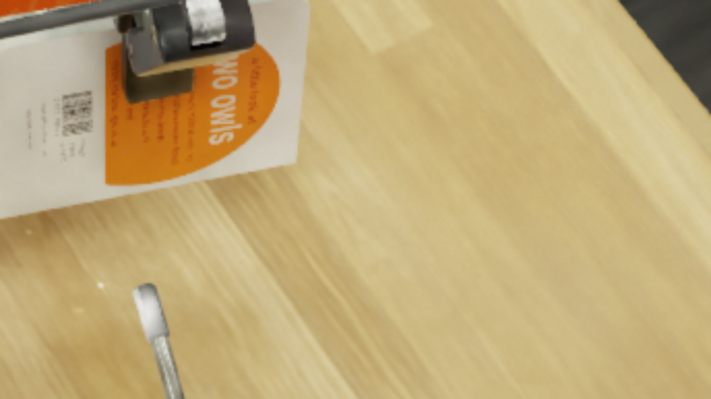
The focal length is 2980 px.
The camera sees the spot at pixel (x=116, y=187) at a depth of 0.971m.
The spot at pixel (x=180, y=106) appears at a camera distance of 0.945m.
The spot at pixel (x=373, y=145) appears at a camera distance of 1.056m.
From the spot at pixel (x=96, y=261) to the spot at pixel (x=306, y=383) it is 0.085m.
The camera sees the spot at pixel (x=306, y=383) at a depth of 1.001m.
The segment joining the spot at pixel (x=180, y=106) and the spot at pixel (x=282, y=244) has a length of 0.101m.
The estimated depth of the spot at pixel (x=96, y=261) from the camera is 1.020m.
The camera sees the spot at pixel (x=335, y=298) at a depth of 1.020m.
